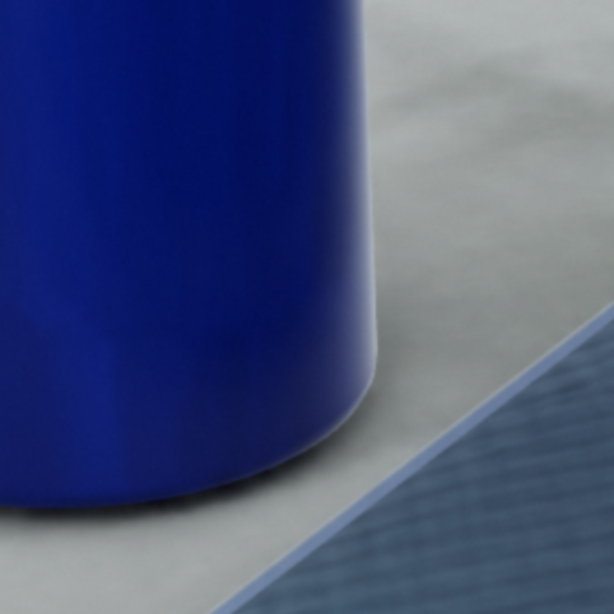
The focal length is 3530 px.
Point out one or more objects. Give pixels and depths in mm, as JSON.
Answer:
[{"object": "blue cup", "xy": [167, 102], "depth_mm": 392}]

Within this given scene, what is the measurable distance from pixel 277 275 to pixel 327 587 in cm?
6.5

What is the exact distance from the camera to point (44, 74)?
388mm

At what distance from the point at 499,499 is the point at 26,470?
0.219 ft

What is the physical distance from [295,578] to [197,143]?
6.2 centimetres

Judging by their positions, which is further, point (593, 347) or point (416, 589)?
point (593, 347)

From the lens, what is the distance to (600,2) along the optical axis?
565mm

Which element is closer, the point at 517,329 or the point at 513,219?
the point at 517,329

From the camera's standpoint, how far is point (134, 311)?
0.401 m

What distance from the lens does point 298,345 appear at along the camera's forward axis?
0.415 metres

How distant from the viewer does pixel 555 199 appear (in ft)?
1.621

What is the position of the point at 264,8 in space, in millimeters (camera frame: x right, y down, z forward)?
(-5, -33, 395)

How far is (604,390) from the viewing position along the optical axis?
1.279 ft

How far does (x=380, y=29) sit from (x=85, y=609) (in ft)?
0.604

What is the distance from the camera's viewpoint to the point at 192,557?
0.405 m

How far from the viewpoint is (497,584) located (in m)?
0.351

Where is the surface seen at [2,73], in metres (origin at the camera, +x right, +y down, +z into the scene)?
(-0.034, -0.026, 0.388)

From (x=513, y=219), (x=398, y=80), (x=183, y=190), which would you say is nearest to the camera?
(x=183, y=190)
